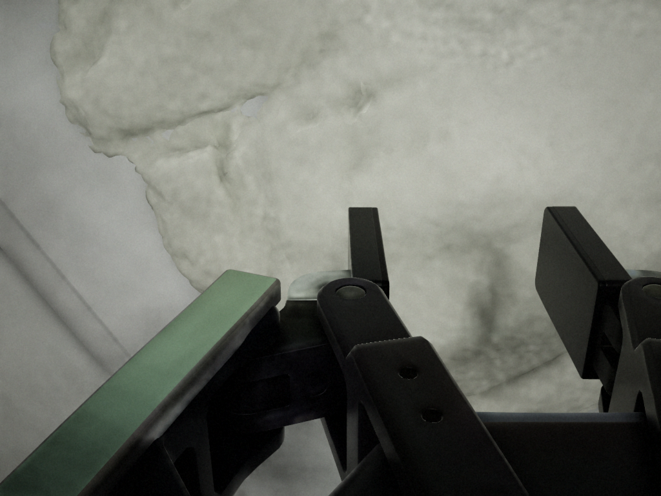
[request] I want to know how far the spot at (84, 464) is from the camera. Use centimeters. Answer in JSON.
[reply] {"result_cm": 8.2}
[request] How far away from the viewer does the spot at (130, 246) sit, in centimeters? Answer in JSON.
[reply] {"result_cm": 24.3}
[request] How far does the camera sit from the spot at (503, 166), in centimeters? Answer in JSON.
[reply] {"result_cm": 20.1}
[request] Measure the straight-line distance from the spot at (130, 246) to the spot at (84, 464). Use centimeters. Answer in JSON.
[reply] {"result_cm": 16.8}
